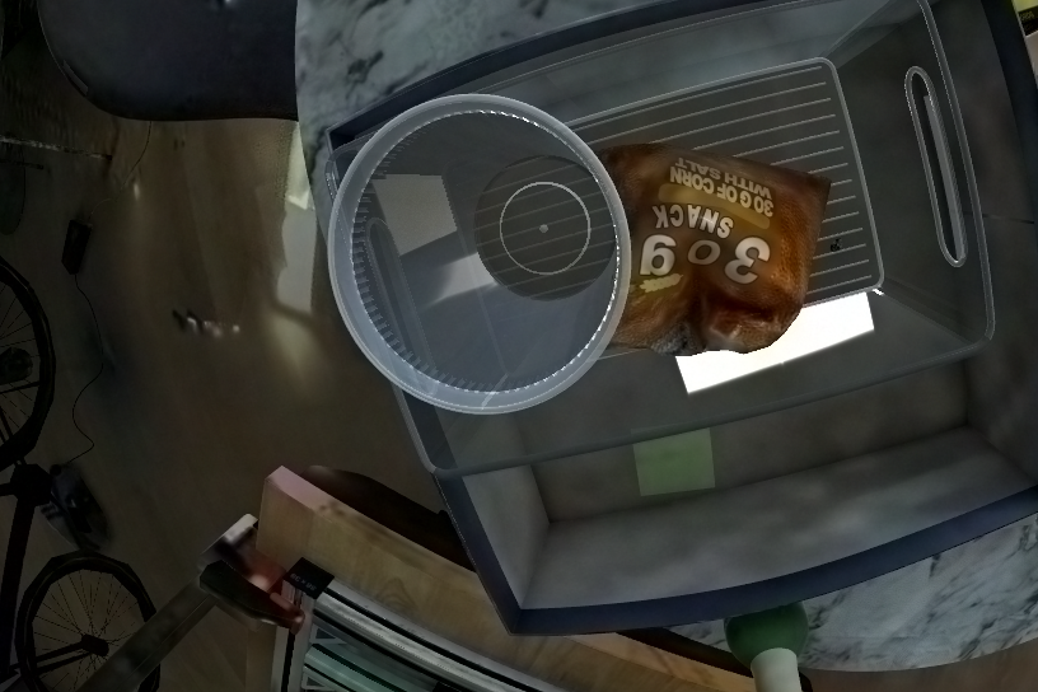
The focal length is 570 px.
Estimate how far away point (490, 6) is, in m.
0.311
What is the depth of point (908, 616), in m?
0.371
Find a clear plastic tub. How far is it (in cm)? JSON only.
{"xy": [415, 229], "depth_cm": 26.2}
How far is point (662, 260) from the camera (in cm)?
23.4
